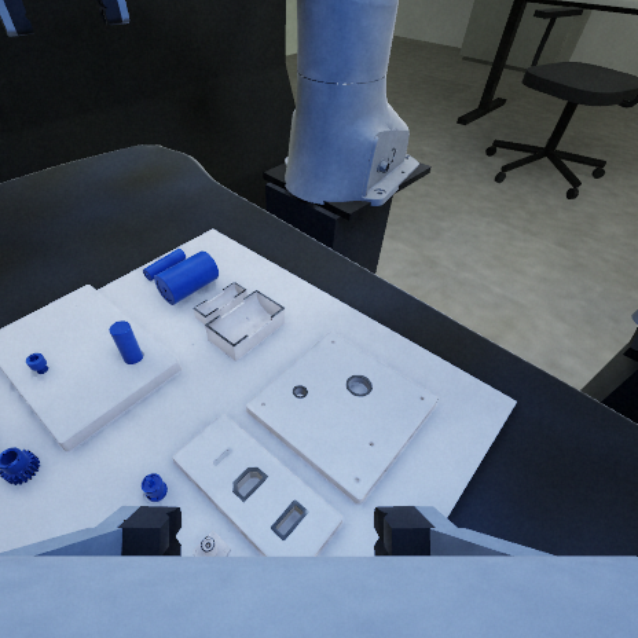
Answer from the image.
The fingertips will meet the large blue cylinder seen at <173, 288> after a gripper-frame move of 11 cm left, 12 cm up and 26 cm forward.
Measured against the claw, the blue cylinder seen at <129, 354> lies left.
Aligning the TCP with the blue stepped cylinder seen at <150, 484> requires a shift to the left.
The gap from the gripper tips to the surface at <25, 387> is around 29 cm.
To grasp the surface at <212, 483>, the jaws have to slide left.
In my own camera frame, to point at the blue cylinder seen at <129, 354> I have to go up.
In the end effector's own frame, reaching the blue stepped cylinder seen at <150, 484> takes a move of 9 cm left, 3 cm down and 16 cm forward.
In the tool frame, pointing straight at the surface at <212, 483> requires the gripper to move down.
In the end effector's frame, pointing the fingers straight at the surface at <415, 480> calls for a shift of 9 cm right and 3 cm down.
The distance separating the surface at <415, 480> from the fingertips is 20 cm.
